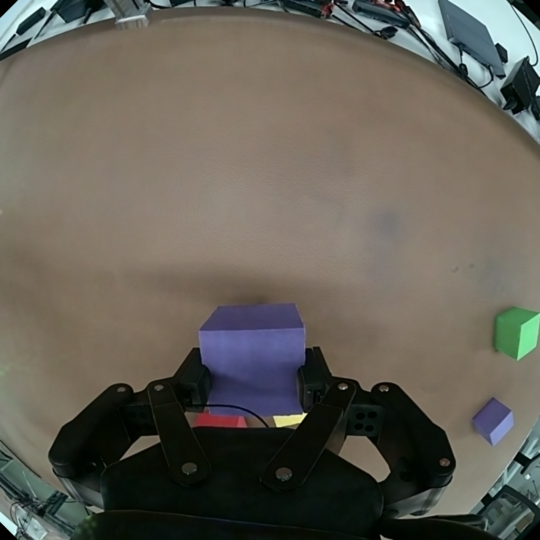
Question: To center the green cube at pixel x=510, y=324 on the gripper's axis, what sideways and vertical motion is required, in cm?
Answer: right by 37.4; down by 3.0

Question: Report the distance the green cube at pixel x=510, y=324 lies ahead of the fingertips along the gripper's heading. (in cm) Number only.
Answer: 8.4

